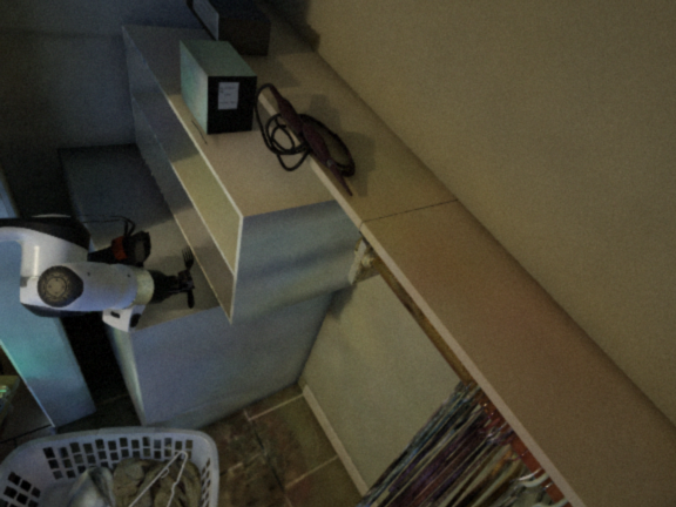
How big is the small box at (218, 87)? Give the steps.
True span ≈ 20.0 cm
Endpoints: (217, 41), (220, 133)
Span in the image = √((220 − 217)² + (133 − 41)²) = 92 px
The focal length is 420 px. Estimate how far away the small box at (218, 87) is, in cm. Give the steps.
Distance from the camera = focal length × true span ÷ span in the image = 420 × 20.0 ÷ 92 = 91.3 cm
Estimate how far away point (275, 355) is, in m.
1.520
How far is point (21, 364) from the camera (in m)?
1.180
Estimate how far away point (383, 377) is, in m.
1.319
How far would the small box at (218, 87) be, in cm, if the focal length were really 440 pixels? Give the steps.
Distance from the camera = focal length × true span ÷ span in the image = 440 × 20.0 ÷ 92 = 95.7 cm
